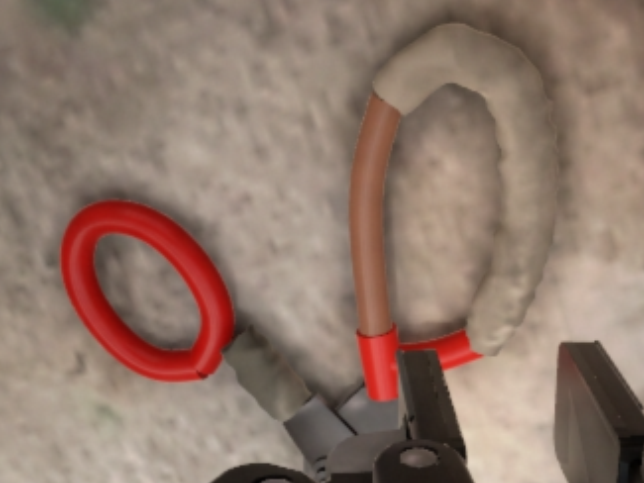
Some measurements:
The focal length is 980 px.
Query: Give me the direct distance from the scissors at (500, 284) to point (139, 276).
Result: 10.0 cm
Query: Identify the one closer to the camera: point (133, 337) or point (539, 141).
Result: Point (539, 141)
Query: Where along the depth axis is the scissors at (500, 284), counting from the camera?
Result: 23.4 cm
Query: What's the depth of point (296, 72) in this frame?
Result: 24.3 cm
